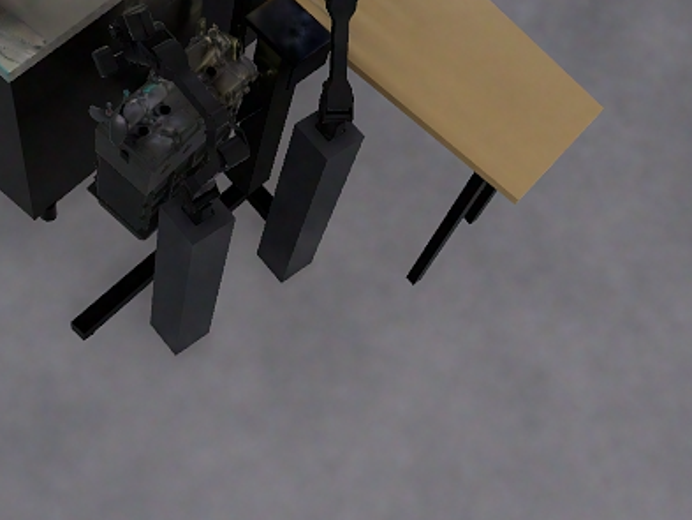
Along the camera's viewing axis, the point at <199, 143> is 2.41 metres out.
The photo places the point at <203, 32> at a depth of 2.47 metres.
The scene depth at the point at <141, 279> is 3.00 metres.
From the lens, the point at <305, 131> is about 2.55 metres away.
